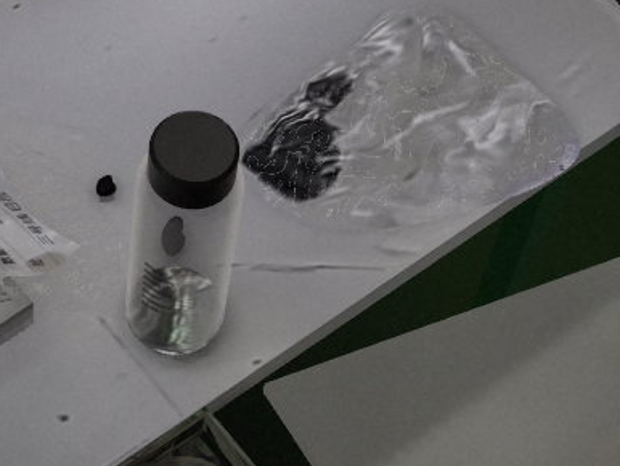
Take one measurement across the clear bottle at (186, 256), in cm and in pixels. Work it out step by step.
Actual size: about 6.9 cm
Opposite edges: (130, 250), (232, 261)
Apparent size = sqrt((232 - 130)^2 + (261 - 250)^2) = 103 px
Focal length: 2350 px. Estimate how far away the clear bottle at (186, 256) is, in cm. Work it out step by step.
Depth = focal length * actual size / apparent size = 2350 * 6.9 / 103 = 157.4 cm
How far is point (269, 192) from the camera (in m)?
1.744
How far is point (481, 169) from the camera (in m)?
1.762
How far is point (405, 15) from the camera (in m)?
1.837
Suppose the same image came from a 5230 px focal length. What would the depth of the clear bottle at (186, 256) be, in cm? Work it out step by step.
Depth = focal length * actual size / apparent size = 5230 * 6.9 / 103 = 350.4 cm
